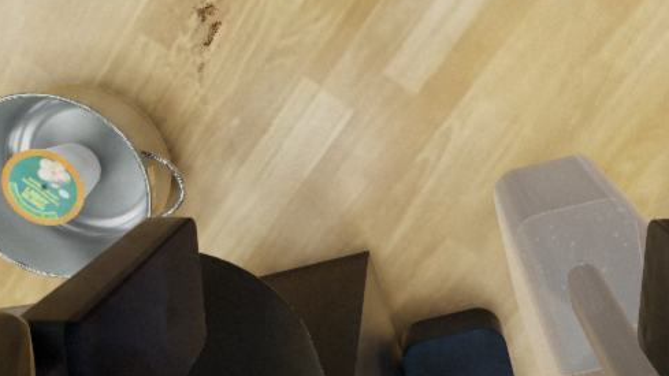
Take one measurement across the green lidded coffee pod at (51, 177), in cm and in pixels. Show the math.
True size ≈ 4.9 cm
Edge pixels: (47, 149), (58, 224)
Size in the image = √((58 − 47)² + (224 − 149)²) = 76 px
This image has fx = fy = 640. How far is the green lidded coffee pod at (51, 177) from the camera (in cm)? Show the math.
Depth = focal length × true size / size in the image = 640 × 4.9 / 76 = 41.3 cm
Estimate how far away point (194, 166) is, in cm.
44.9
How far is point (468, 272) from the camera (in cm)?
47.7
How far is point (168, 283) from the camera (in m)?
0.09
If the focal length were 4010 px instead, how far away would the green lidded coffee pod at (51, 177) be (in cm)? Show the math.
Depth = focal length × true size / size in the image = 4010 × 4.9 / 76 = 258.5 cm
